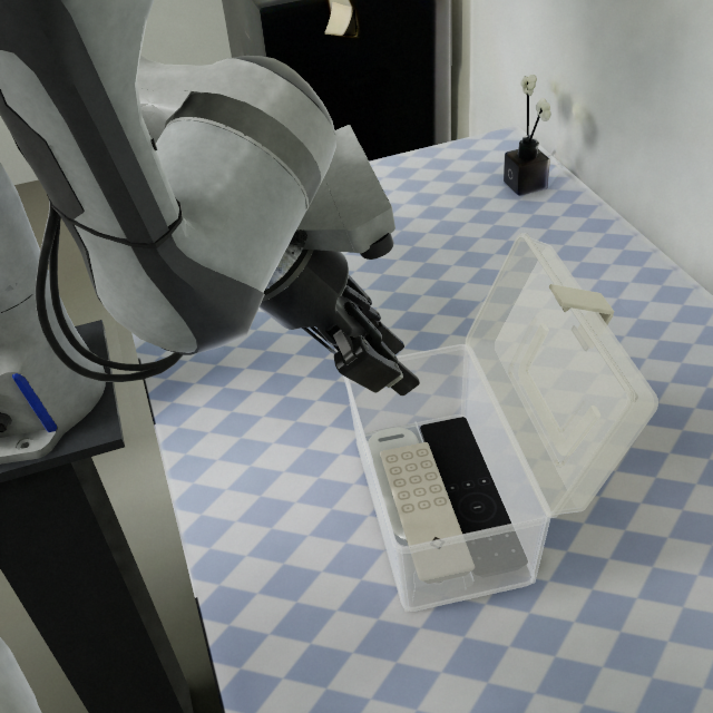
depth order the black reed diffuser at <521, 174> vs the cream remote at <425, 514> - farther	black reed diffuser
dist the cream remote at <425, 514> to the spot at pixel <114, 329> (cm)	162
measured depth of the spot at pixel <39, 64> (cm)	31
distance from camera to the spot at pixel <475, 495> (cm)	70
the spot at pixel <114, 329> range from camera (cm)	212
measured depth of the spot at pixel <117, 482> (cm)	173
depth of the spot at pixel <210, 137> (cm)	45
